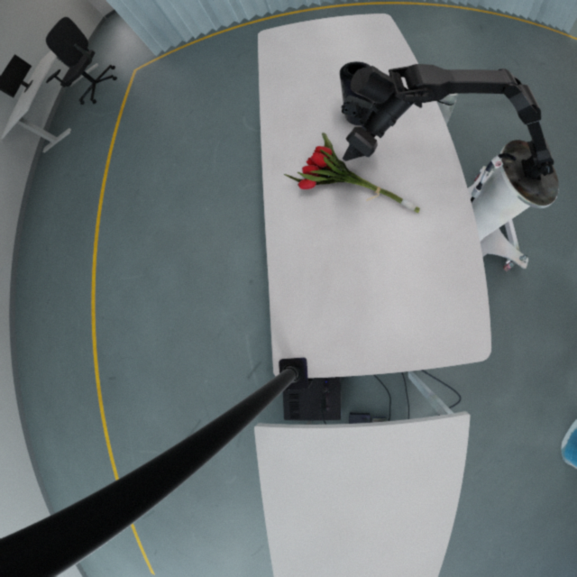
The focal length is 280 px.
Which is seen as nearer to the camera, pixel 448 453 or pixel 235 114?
pixel 448 453

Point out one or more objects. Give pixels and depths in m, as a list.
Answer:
- red flowers (324, 169): 0.722 m

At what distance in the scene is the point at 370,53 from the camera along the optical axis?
75.4 cm

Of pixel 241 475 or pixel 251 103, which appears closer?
pixel 241 475

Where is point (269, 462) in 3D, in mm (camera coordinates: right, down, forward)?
(-56, 499, 706)

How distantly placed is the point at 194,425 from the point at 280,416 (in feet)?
1.916

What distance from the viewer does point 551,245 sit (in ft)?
3.819

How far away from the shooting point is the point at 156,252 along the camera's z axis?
175.2 centimetres

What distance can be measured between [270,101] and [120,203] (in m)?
1.674

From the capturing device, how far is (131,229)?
6.025 feet

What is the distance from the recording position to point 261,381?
1500 millimetres

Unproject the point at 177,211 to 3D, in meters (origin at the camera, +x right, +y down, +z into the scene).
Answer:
(-0.746, -0.516, 1.745)

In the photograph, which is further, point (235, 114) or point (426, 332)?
point (235, 114)

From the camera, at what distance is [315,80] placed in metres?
0.789

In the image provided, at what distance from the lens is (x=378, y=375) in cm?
136.1

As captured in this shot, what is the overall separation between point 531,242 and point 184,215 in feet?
7.133

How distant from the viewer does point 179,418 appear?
5.252ft

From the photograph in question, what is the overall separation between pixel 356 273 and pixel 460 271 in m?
0.280
